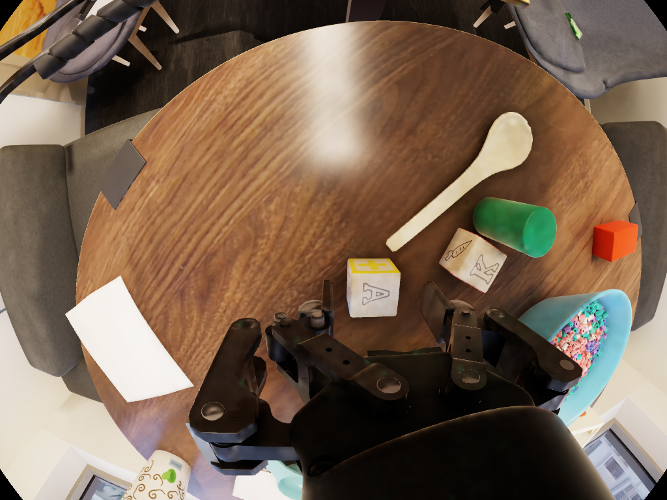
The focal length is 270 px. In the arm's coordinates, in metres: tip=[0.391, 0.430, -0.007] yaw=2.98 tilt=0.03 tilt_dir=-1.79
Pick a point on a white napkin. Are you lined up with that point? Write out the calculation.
White napkin: at (131, 355)
Going straight down, the gripper lands at: (370, 283)
Offset right in the picture ≈ -0.221 m
Offset up in the picture ≈ -0.083 m
Picture right, in the arm's axes = (cos(yaw), sin(yaw)) = (cos(2.98), sin(2.98)) = (-0.987, 0.161)
Picture up, in the arm's axes = (-sin(yaw), cos(yaw)) = (-0.161, -0.987)
Move = offset right · picture right + offset up · picture up = -0.221 · (-0.987, 0.161) + (-0.083) · (-0.161, -0.987) = (0.231, 0.046) m
Goal = tip + move = (0.391, 0.430) + (0.231, 0.046) = (0.622, 0.476) m
Length of the move = √(0.231² + 0.046²) = 0.236 m
Lined up (within 0.02 m)? 0.236 ≥ 0.02, so no
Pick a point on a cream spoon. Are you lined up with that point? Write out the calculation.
Cream spoon: at (510, 140)
Going straight down, the gripper lands at: (370, 283)
Offset right in the picture ≈ 0.105 m
Offset up in the picture ≈ 0.109 m
Picture right, in the arm's axes = (cos(yaw), sin(yaw)) = (cos(2.98), sin(2.98)) = (-0.987, 0.161)
Picture up, in the arm's axes = (-sin(yaw), cos(yaw)) = (-0.161, -0.987)
Move = offset right · picture right + offset up · picture up = 0.105 · (-0.987, 0.161) + 0.109 · (-0.161, -0.987) = (-0.121, -0.091) m
Goal = tip + move = (0.391, 0.430) + (-0.121, -0.091) = (0.270, 0.339) m
Length of the move = √((-0.121)² + (-0.091)²) = 0.151 m
Lined up (within 0.02 m)? 0.151 ≥ 0.02, so no
